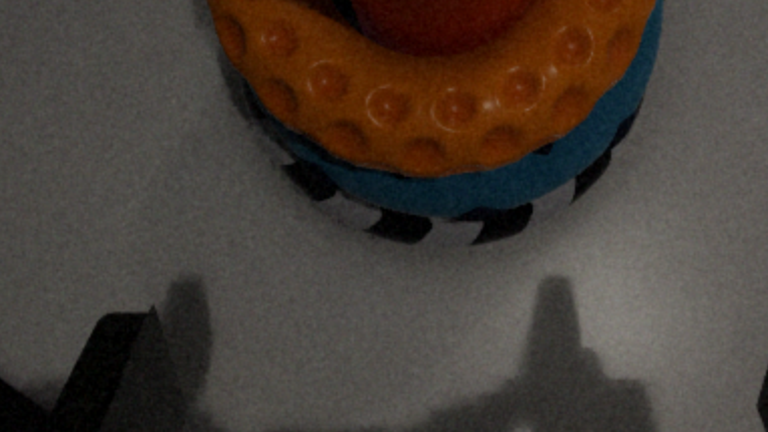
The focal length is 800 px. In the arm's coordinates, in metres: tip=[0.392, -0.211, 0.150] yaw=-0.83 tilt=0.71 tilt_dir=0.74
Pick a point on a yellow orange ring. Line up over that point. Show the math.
Yellow orange ring: pixel (588, 21)
Going straight down, the gripper lands at: (464, 292)
Error right in the picture ≈ 0.022 m
Error up in the picture ≈ 0.049 m
Picture right, in the arm's axes = (cos(yaw), sin(yaw)) = (cos(-0.83), sin(-0.83)) = (0.675, -0.738)
Picture up, in the arm's axes = (-sin(yaw), cos(yaw)) = (0.738, 0.675)
Move = error right × picture right + error up × picture up = 0.022 × (0.675, -0.738) + 0.049 × (0.738, 0.675) = (0.051, 0.017) m
Goal = tip + move = (0.392, -0.211) + (0.051, 0.017) = (0.443, -0.194) m
Distance to move = √(0.051² + 0.017²) = 0.054 m
Lined up to begin with (within 0.02 m)? 0.054 ≥ 0.02, so no
